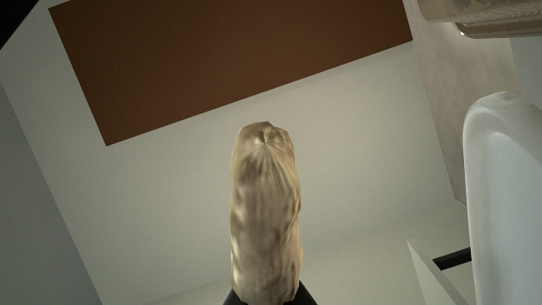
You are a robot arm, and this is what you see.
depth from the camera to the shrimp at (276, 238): 79 mm
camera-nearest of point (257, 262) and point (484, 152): point (257, 262)
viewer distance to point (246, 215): 82 mm
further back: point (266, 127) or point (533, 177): point (533, 177)
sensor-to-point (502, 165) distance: 249 mm
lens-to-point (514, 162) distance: 248 mm
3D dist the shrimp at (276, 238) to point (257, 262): 8 mm
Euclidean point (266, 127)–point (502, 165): 194 mm
